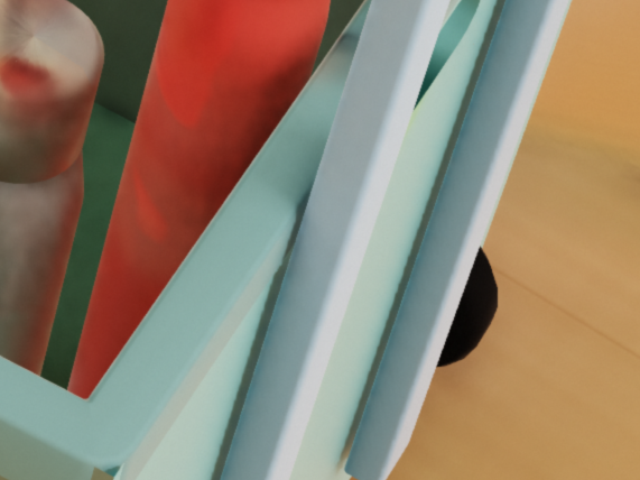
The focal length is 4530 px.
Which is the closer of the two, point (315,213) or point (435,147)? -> point (315,213)
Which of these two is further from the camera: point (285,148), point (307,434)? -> point (307,434)
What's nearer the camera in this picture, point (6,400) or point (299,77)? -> point (6,400)
